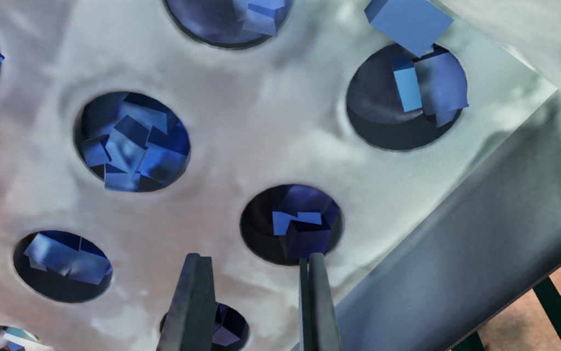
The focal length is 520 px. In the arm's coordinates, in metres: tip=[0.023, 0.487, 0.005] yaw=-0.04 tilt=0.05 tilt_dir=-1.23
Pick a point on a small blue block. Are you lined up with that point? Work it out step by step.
Small blue block: at (404, 16)
Where the gripper would land: (258, 205)
Error right in the picture: about 0.036 m
Error up in the picture: about 0.073 m
Picture right, in the arm's axes = (cos(yaw), sin(yaw)) = (cos(-0.04), sin(-0.04)) = (0.999, -0.040)
Picture up, in the arm's axes = (-sin(yaw), cos(yaw)) = (0.040, 0.999)
Move = error right * picture right + error up * picture up = 0.036 * (0.999, -0.040) + 0.073 * (0.040, 0.999) = (0.039, 0.071) m
New position = tip + move = (0.023, 0.487) + (0.039, 0.071) = (0.062, 0.558) m
Distance to move = sqrt(0.039^2 + 0.071^2) = 0.081 m
Lined up (within 0.02 m)? 0.081 >= 0.02, so no
